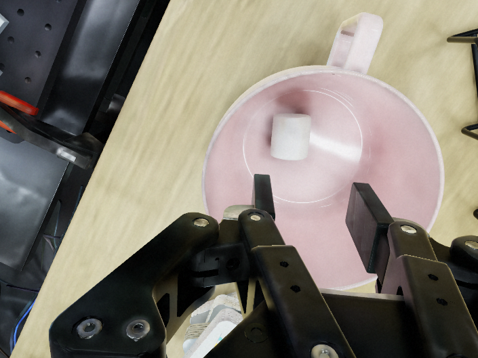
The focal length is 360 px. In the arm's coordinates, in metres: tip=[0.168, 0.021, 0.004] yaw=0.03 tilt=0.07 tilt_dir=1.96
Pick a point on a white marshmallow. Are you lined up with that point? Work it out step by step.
White marshmallow: pixel (293, 135)
Where the gripper would land: (294, 149)
Offset right in the image ~ -0.002 m
Offset up in the image ~ 0.010 m
Image right, in the arm's axes = (cos(yaw), sin(yaw)) = (cos(0.03), sin(0.03)) = (1.000, 0.030)
Image up, in the arm's axes = (-sin(yaw), cos(yaw)) = (-0.030, 1.000)
Move = offset right * image right + offset up * image up = -0.002 * (1.000, 0.030) + 0.010 * (-0.030, 1.000) = (-0.002, 0.010) m
New position = tip + move = (0.168, 0.021) + (-0.002, 0.010) = (0.166, 0.031) m
Distance to move = sqrt((-0.002)**2 + 0.010**2) = 0.010 m
Lined up (within 0.02 m)? 0.010 < 0.02, so yes
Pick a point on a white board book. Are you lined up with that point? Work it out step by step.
White board book: pixel (192, 330)
Where the gripper would land: (294, 149)
Offset right in the image ~ -0.062 m
Offset up in the image ~ -0.155 m
Image right, in the arm's axes = (cos(yaw), sin(yaw)) = (cos(0.03), sin(0.03)) = (1.000, 0.030)
Image up, in the arm's axes = (-sin(yaw), cos(yaw)) = (-0.030, 1.000)
Move = offset right * image right + offset up * image up = -0.062 * (1.000, 0.030) + (-0.155) * (-0.030, 1.000) = (-0.057, -0.157) m
New position = tip + move = (0.168, 0.021) + (-0.057, -0.157) = (0.111, -0.136) m
Distance to move = sqrt((-0.057)**2 + (-0.157)**2) = 0.167 m
Lined up (within 0.02 m)? 0.167 >= 0.02, so no
